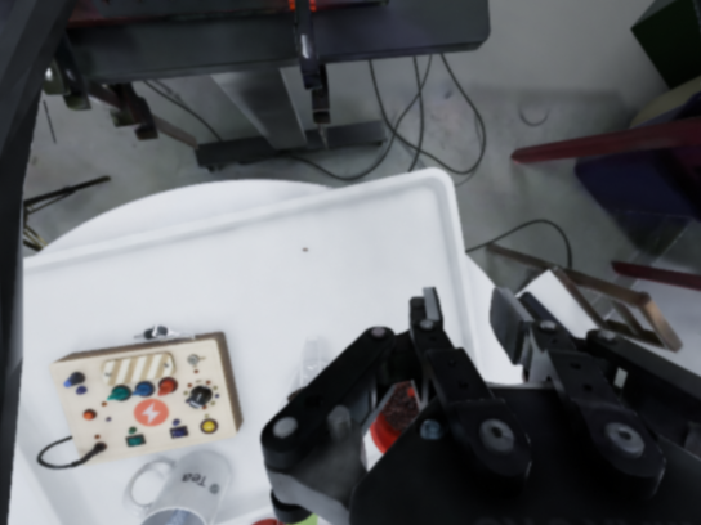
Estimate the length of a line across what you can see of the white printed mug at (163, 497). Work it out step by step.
Physical size ≈ 11.8 cm
Opposite edges: (127, 483), (214, 516)
Size in pixels = √((214 - 127)² + (516 - 483)²) = 93 px
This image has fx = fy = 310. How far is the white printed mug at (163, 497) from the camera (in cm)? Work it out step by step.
Distance from the camera = focal length · physical size / size in pixels = 310 · 11.8 / 93 = 39.3 cm
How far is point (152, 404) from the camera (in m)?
0.42
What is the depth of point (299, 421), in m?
0.08
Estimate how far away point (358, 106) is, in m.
1.10
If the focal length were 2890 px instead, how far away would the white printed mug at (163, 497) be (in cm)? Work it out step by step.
Distance from the camera = focal length · physical size / size in pixels = 2890 · 11.8 / 93 = 366.7 cm
